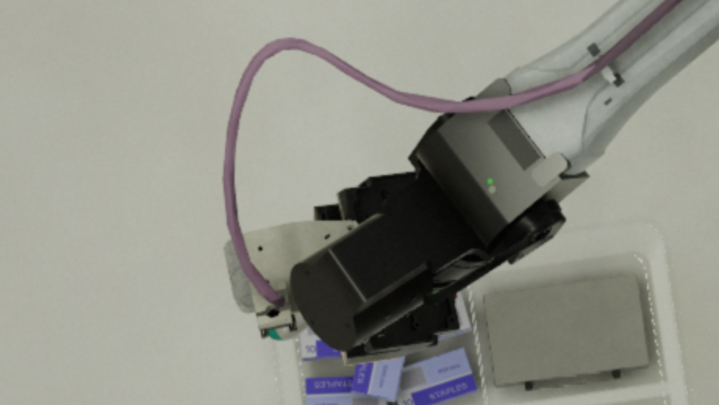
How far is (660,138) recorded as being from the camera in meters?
2.99

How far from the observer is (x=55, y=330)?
9.804 feet

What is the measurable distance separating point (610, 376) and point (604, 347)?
19mm

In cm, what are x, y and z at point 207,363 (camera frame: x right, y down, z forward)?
(-9.6, 10.1, 297.9)

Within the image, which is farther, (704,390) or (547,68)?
(704,390)

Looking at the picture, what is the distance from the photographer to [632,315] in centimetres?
295.4

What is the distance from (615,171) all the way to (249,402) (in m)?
0.27

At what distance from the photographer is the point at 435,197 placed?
2640 millimetres

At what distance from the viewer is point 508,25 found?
9.866 ft

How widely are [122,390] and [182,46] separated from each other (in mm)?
224

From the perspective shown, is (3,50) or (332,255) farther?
(3,50)

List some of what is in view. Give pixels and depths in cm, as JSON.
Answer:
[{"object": "flat grey case", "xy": [586, 352], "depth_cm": 295.2}]

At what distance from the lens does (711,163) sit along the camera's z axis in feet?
9.79

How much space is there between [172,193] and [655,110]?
0.31 meters

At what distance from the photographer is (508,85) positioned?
2587 mm

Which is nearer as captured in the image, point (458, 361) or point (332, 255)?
point (332, 255)

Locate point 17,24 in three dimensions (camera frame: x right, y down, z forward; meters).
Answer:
(-0.218, -0.114, 3.025)

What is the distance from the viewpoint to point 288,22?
3.02m
